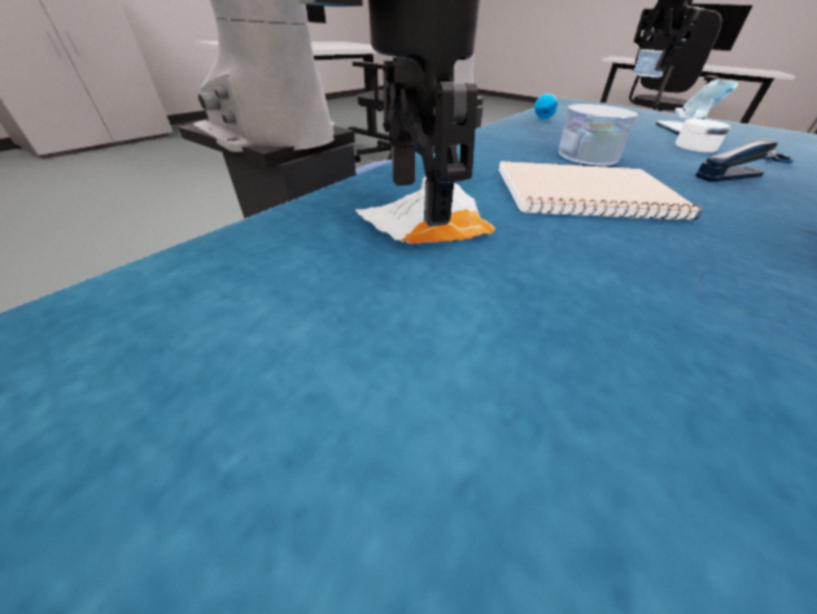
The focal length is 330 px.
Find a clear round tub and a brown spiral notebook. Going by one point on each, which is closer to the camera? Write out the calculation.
Clear round tub: at (582, 151), depth ≈ 51.5 cm
Brown spiral notebook: at (547, 194), depth ≈ 38.6 cm
Compare the depths: 38.6 < 51.5
Answer: brown spiral notebook
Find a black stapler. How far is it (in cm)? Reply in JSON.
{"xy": [720, 162], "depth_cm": 47.3}
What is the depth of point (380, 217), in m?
0.319
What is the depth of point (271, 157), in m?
0.443
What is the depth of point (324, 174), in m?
0.517
